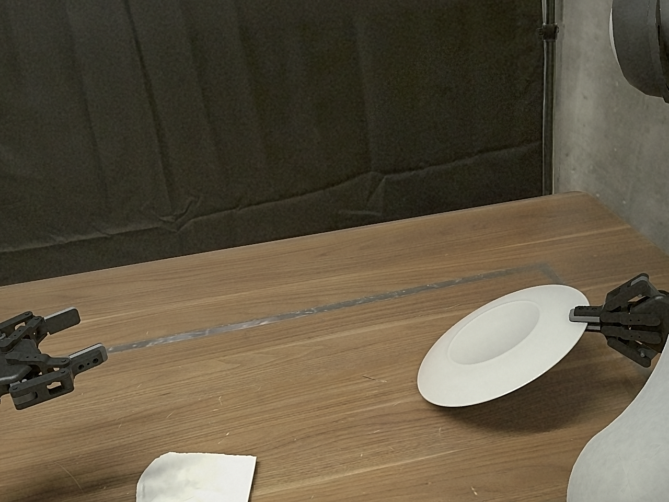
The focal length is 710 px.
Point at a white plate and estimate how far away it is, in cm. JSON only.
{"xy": [485, 340], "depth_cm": 98.1}
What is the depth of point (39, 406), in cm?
104.1
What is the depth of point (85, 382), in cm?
108.1
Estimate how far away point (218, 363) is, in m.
1.101
